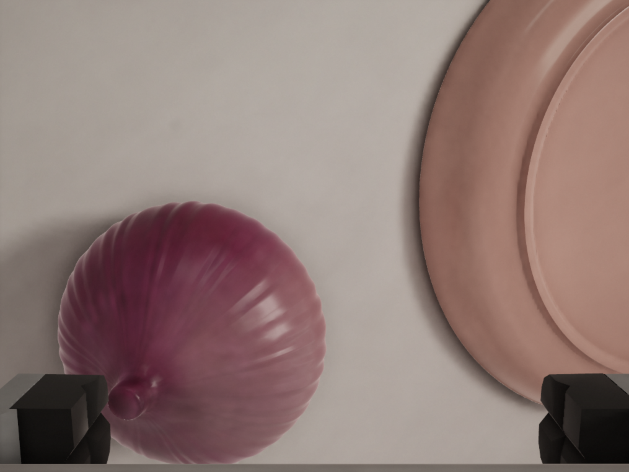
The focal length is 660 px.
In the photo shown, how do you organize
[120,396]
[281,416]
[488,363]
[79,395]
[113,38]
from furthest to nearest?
[488,363], [113,38], [281,416], [120,396], [79,395]

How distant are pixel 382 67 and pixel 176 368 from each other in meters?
0.12

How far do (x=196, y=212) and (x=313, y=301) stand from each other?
3.9 cm

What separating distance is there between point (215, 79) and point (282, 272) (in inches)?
2.91

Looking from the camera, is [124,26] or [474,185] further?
[474,185]

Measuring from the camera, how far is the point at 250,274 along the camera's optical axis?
0.546 ft

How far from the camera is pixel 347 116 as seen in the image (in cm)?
22.4

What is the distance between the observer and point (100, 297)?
167 millimetres

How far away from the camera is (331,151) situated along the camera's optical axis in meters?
0.23

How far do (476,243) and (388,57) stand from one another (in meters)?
0.07

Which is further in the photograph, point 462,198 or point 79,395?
point 462,198

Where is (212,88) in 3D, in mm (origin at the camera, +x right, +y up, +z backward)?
(-32, 47, -210)

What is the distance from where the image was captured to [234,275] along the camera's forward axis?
16.5 centimetres

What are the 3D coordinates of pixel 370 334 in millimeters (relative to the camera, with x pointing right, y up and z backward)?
(21, -36, -244)

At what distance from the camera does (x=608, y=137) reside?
0.23 metres

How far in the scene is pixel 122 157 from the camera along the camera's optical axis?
0.679 feet

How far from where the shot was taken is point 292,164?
0.730 ft

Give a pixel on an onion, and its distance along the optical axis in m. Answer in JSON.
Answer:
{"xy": [222, 290], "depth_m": 0.163}
